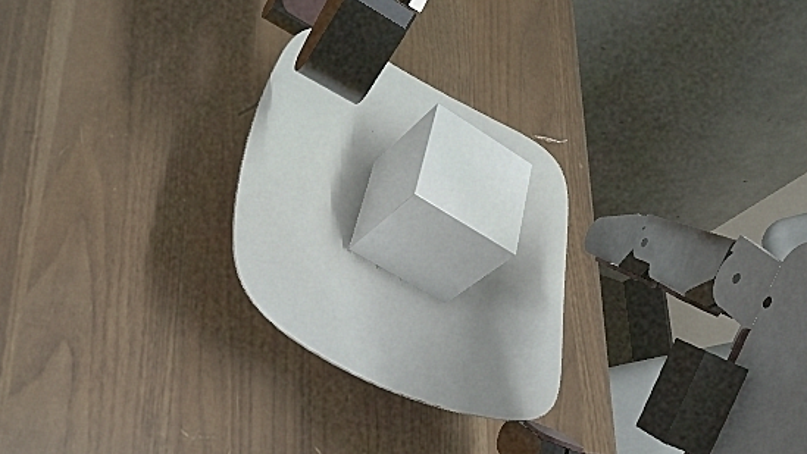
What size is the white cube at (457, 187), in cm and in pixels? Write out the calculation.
Real span: about 9.1 cm
Opposite edges: (401, 277), (490, 136)
Span in pixels = sqrt((490 - 401)^2 + (277 - 136)^2) = 167 px
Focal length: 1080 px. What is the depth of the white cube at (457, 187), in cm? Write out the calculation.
Depth = focal length * real span / span in pixels = 1080 * 9.1 / 167 = 58.9 cm
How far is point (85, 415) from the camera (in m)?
0.532
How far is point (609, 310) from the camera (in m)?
2.110
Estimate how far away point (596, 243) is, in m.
0.580
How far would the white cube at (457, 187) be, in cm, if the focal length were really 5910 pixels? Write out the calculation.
Depth = focal length * real span / span in pixels = 5910 * 9.1 / 167 = 322.0 cm
